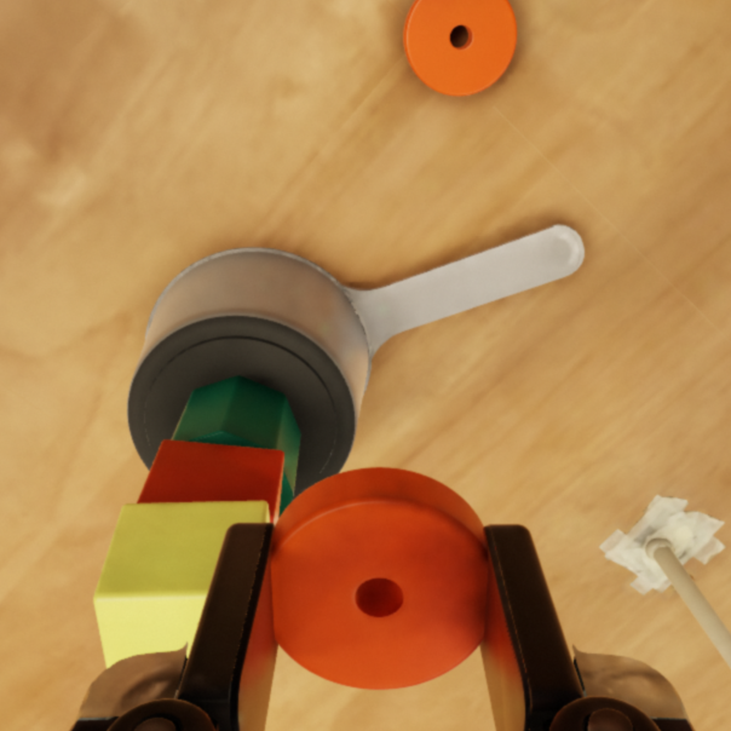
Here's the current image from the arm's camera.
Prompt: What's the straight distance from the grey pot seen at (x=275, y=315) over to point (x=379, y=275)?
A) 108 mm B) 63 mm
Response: B

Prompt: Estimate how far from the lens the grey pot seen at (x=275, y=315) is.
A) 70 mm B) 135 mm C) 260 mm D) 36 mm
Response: C

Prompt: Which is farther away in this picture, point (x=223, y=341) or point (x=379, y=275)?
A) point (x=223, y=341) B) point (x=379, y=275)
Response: B

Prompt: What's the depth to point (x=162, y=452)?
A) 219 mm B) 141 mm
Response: A

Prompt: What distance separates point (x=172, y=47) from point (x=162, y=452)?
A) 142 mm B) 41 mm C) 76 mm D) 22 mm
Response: A

